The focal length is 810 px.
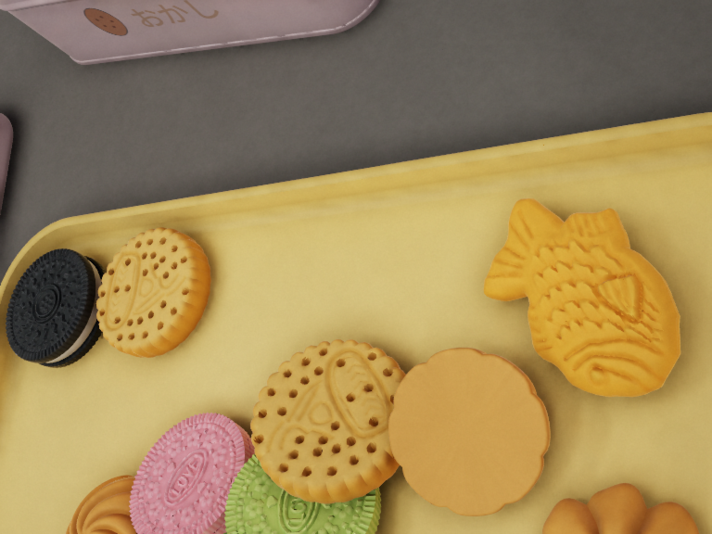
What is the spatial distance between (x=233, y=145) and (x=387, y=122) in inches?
2.73

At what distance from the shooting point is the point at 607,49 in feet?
0.821

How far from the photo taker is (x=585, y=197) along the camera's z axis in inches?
9.18

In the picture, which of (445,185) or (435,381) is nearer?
(435,381)

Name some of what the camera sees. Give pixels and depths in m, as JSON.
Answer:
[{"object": "orange fish shaped cookie", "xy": [593, 298], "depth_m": 0.204}, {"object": "black round cookie", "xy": [59, 308], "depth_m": 0.314}]

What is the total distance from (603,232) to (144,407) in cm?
17.3

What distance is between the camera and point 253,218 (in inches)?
11.59

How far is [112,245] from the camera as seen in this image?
330 millimetres

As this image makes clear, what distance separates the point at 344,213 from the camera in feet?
0.903

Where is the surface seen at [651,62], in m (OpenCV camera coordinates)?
(0.088, -0.061, 0.241)

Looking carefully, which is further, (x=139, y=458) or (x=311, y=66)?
(x=311, y=66)

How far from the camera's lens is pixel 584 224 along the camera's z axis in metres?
0.213

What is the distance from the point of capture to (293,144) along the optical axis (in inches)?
11.96

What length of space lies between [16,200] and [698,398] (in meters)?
0.311

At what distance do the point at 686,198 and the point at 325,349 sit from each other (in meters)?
0.111

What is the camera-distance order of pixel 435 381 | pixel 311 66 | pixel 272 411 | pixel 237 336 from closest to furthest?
pixel 435 381, pixel 272 411, pixel 237 336, pixel 311 66

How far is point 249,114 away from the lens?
32.1 centimetres

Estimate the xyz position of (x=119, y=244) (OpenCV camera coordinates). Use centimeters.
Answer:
(-9.6, -0.9, 32.8)
